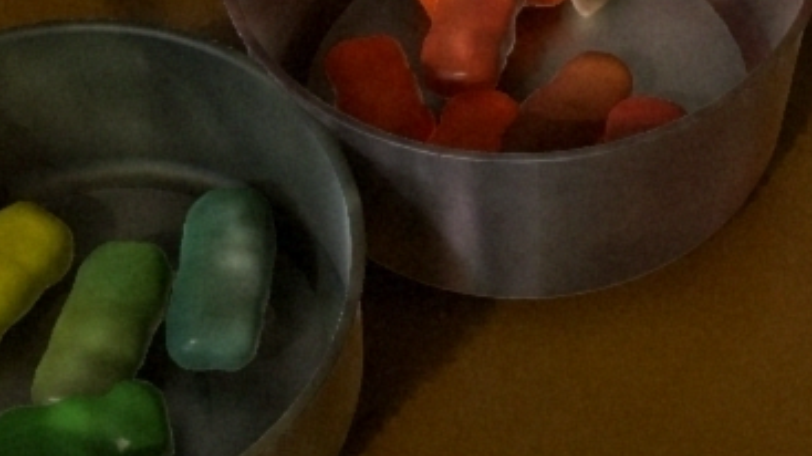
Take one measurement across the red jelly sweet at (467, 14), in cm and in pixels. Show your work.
Actual span ~ 1.1 cm
Opposite edges: (436, 4), (515, 30)
Span in the image = sqrt((515 - 436)**2 + (30 - 4)**2) = 83 px
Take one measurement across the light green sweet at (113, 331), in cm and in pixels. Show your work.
Actual span ~ 1.1 cm
Opposite edges: (61, 310), (148, 346)
Span in the image = sqrt((148 - 61)**2 + (346 - 310)**2) = 94 px
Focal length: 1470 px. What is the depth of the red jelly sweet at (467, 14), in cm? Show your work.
Depth = focal length * actual span / span in the image = 1470 * 1.1 / 83 = 19.5 cm
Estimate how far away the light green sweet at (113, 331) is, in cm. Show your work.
Depth = focal length * actual span / span in the image = 1470 * 1.1 / 94 = 17.2 cm
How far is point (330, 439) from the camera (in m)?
0.16
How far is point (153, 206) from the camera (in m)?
0.19
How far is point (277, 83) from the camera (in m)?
0.17
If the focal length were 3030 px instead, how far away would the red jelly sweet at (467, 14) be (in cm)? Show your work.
Depth = focal length * actual span / span in the image = 3030 * 1.1 / 83 = 40.2 cm
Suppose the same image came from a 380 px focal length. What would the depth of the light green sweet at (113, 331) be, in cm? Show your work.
Depth = focal length * actual span / span in the image = 380 * 1.1 / 94 = 4.4 cm
